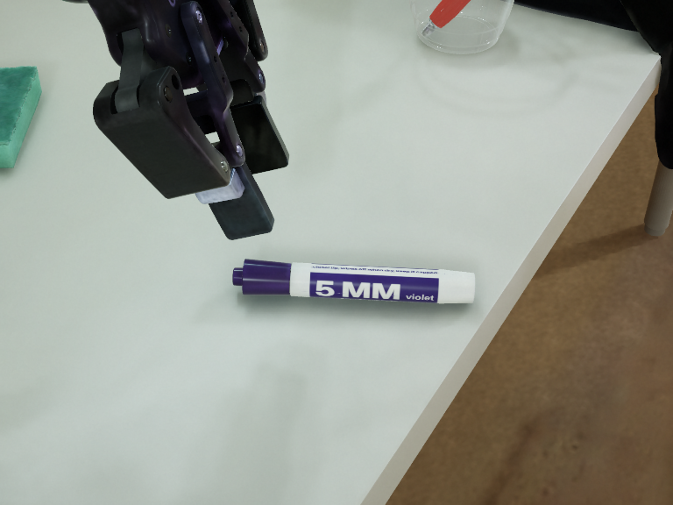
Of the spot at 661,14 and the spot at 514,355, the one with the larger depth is the spot at 514,355.
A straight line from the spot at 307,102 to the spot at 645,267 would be 1.1 meters long.
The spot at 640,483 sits 1.4 meters from the camera.
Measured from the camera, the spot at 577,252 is 1.7 meters away.
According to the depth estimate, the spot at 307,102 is 0.7 meters from the camera.
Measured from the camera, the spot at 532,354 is 1.6 meters away.
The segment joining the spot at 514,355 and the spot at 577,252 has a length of 0.3 meters.
